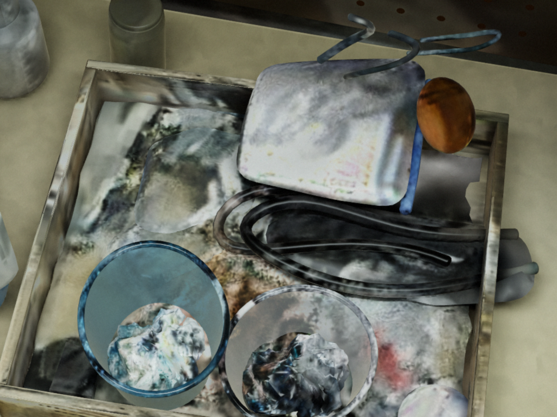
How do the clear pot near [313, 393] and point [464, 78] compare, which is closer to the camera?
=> the clear pot near [313, 393]
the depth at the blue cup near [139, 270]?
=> ~70.3cm
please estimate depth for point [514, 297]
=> ~72.5cm
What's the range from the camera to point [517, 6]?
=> ~82.2cm
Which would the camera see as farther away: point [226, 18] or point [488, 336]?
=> point [226, 18]
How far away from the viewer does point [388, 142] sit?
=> ~74.2cm
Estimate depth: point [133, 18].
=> ~76.5cm
